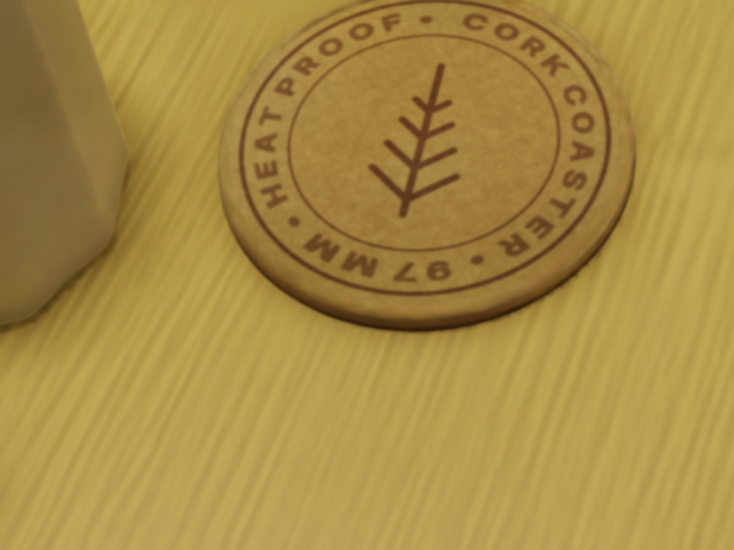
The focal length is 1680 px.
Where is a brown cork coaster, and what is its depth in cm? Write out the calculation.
Position in the image: (486, 115)
Edges: (217, 158), (635, 158)
Apparent size = 635 - 217 = 418 px
Actual size: about 9.7 cm
Depth = focal length * actual size / apparent size = 1680 * 9.7 / 418 = 39.0 cm
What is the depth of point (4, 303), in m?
0.373
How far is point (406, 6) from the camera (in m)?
0.417
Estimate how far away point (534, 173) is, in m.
0.381
